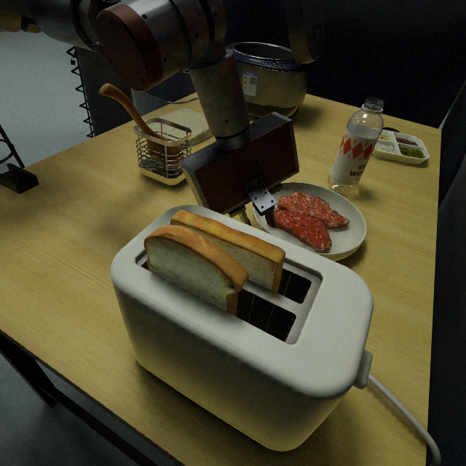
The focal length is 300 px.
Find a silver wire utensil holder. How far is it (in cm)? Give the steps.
Pixel: (159, 175)
Endpoints: (162, 118), (162, 182)
Apparent size = 182 - 118 = 64 px
Real size: about 13.4 cm
Depth = focal length * real size / apparent size = 300 * 13.4 / 64 = 62.8 cm
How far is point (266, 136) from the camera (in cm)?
39.0
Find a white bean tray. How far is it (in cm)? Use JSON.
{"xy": [394, 136], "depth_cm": 89.4}
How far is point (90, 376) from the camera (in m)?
0.348
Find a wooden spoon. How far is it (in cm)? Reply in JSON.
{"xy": [132, 109], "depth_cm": 52.4}
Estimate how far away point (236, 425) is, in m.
0.307
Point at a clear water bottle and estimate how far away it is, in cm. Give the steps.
Pixel: (344, 164)
Endpoints: (342, 138), (372, 151)
Apparent size = sqrt((372 - 342)^2 + (151 - 138)^2) = 33 px
Real size: about 6.6 cm
Depth = focal length * real size / apparent size = 300 * 6.6 / 33 = 60.0 cm
